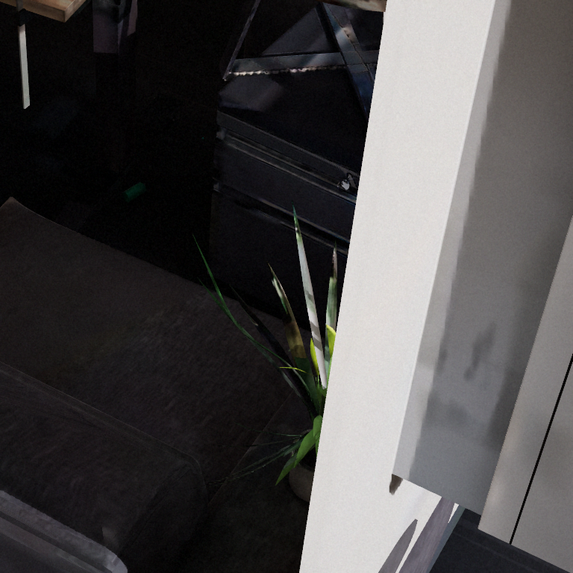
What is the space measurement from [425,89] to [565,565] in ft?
2.797

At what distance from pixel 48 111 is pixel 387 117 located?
2.726 metres

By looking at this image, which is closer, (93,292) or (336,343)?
(336,343)

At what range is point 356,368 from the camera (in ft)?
5.224

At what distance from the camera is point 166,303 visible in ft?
9.531

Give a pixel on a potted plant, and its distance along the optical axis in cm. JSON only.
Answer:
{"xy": [301, 377], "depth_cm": 231.4}

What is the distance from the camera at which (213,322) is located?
287.5 centimetres

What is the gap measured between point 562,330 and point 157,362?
1.236 m

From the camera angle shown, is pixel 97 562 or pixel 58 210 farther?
pixel 58 210

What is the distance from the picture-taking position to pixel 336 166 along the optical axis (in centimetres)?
298.8

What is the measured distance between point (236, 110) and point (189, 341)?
54.7cm

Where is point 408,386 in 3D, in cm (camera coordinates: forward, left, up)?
(191.4, -16.6, -13.6)

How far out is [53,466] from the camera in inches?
84.16

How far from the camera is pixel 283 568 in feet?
7.321

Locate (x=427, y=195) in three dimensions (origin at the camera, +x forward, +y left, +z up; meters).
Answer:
(1.572, -0.158, 0.102)

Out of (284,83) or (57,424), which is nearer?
(57,424)

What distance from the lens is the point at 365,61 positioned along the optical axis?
3.148 meters

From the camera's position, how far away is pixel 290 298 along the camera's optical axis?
332.4 centimetres
